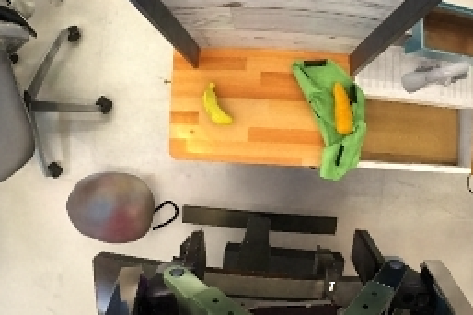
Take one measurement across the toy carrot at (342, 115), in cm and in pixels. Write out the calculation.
Physical span ≈ 10.1 cm
Edge pixels: (341, 84), (344, 134)
Span in pixels = √((344 - 341)² + (134 - 84)²) = 50 px
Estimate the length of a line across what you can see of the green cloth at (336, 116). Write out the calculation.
Physical span ≈ 24.0 cm
Edge pixels: (321, 59), (351, 168)
Span in pixels = √((351 - 321)² + (168 - 59)²) = 113 px
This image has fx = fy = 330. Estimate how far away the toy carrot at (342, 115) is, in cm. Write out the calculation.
Depth = focal length × physical span / span in pixels = 330 × 10.1 / 50 = 66.7 cm
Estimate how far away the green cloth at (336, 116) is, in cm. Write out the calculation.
Depth = focal length × physical span / span in pixels = 330 × 24.0 / 113 = 70.1 cm
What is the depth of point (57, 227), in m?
1.379
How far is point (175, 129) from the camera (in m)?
0.706
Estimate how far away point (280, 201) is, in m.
1.289
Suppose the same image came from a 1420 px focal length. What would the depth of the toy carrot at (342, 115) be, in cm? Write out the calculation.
Depth = focal length × physical span / span in pixels = 1420 × 10.1 / 50 = 286.8 cm
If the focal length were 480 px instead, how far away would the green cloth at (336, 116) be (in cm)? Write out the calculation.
Depth = focal length × physical span / span in pixels = 480 × 24.0 / 113 = 101.9 cm
